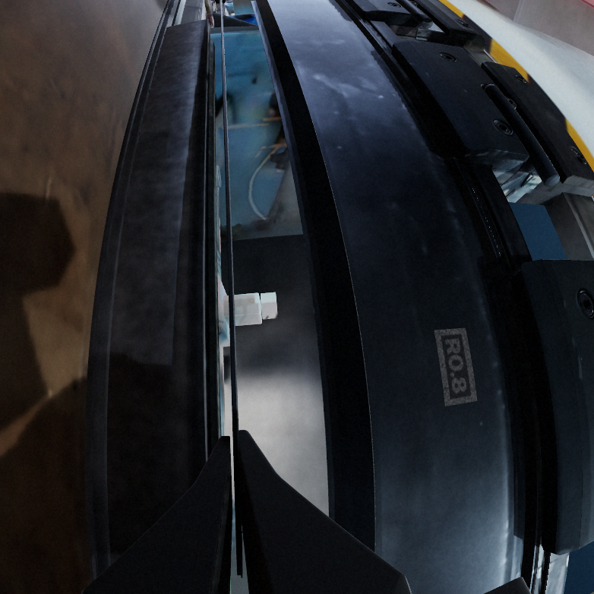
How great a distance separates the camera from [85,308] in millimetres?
120

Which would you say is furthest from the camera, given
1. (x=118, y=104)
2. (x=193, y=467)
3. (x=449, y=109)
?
(x=449, y=109)

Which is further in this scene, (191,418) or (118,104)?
(118,104)

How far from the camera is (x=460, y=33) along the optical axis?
11.17 inches

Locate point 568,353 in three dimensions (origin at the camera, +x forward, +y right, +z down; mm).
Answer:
(132, 134, 22)

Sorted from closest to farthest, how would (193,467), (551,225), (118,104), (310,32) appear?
(193,467)
(118,104)
(310,32)
(551,225)

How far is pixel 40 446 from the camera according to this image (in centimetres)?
7.8

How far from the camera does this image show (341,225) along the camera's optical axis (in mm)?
178

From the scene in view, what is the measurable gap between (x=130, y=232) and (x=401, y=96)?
21.8cm

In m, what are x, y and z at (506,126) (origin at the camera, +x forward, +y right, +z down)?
(0.194, 0.150, -0.119)

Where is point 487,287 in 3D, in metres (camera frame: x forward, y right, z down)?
(0.167, 0.102, -0.007)

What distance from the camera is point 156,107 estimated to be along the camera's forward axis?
0.198 metres

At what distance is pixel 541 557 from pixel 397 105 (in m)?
0.290

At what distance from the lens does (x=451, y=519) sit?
12.2cm

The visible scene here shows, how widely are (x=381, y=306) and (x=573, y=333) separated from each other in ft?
0.342

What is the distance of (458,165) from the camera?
194 mm

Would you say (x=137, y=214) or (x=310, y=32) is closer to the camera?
(x=137, y=214)

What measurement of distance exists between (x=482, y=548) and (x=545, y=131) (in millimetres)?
287

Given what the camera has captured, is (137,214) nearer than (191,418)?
No

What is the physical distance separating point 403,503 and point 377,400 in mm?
47

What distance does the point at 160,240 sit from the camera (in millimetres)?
154

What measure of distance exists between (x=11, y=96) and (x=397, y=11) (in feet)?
1.204

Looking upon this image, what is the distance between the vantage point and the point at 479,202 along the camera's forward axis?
18.6 centimetres
